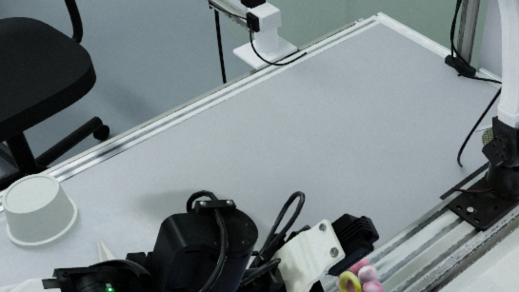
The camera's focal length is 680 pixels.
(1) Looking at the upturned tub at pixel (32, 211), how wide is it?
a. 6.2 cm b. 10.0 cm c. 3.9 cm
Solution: b.
